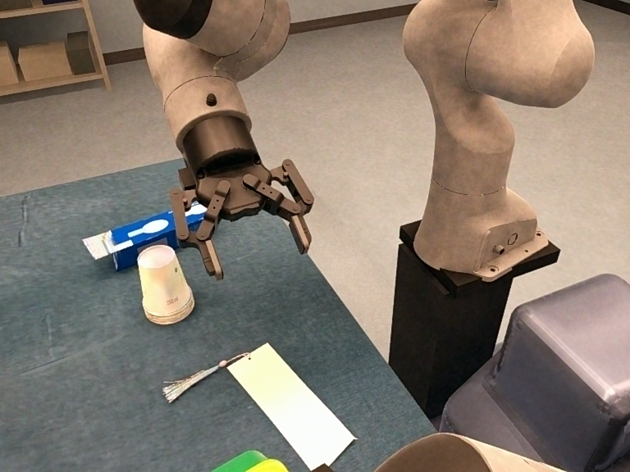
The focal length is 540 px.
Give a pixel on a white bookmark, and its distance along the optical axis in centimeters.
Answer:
(319,428), 67.0 centimeters

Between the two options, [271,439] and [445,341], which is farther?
[445,341]

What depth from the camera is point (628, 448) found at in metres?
0.727

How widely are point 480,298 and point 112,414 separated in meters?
0.586

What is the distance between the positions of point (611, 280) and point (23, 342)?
883 millimetres

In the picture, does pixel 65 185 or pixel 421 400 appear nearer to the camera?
pixel 421 400

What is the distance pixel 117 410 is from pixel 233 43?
47.9 cm

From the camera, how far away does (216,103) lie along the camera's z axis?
0.570 m

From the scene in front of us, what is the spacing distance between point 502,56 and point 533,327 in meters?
0.373

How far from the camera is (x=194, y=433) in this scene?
0.672m

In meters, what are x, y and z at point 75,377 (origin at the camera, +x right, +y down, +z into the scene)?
(-0.328, 0.194, 0.744)

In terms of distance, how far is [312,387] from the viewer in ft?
2.364

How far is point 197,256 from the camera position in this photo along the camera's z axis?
940mm

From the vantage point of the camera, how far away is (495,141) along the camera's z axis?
0.739 metres

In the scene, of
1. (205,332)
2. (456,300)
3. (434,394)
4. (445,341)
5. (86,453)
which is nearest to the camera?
(86,453)

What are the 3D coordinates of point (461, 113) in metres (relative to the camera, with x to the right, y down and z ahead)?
(0.200, -0.168, 0.740)

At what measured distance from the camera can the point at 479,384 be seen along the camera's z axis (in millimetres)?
905

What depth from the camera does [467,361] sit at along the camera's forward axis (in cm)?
100.5

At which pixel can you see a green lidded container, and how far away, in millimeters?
[257,457], 462 millimeters
